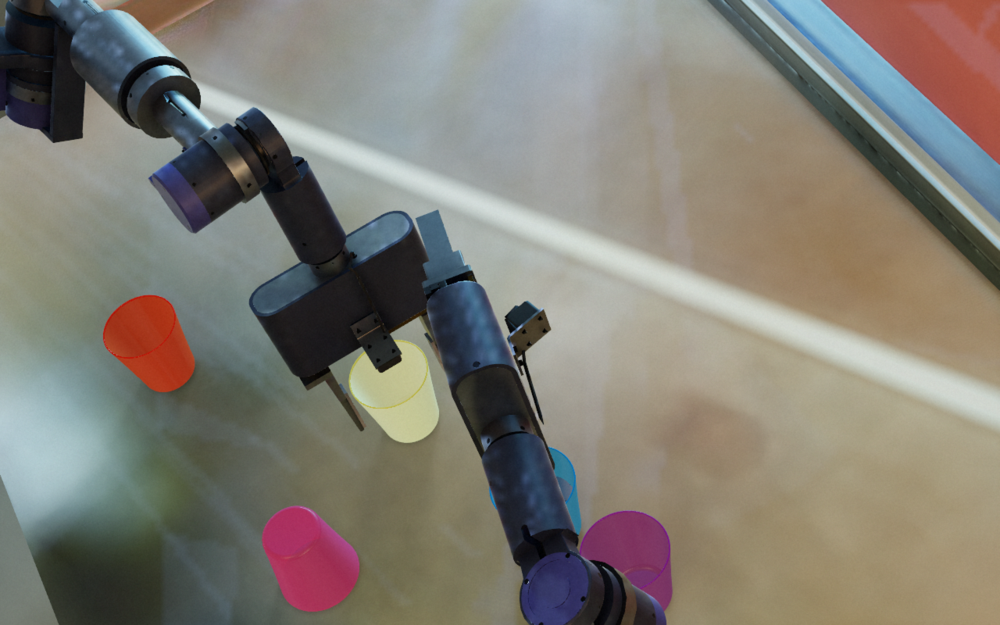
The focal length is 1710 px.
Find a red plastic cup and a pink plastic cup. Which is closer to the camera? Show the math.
Red plastic cup: pixel (164, 344), depth ≈ 173.1 cm
Pink plastic cup: pixel (309, 551), depth ≈ 154.3 cm
Compare the depths: 154.3 < 173.1
Closer to the camera: pink plastic cup
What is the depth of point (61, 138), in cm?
165.0
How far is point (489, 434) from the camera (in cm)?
121.8
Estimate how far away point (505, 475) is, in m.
1.187
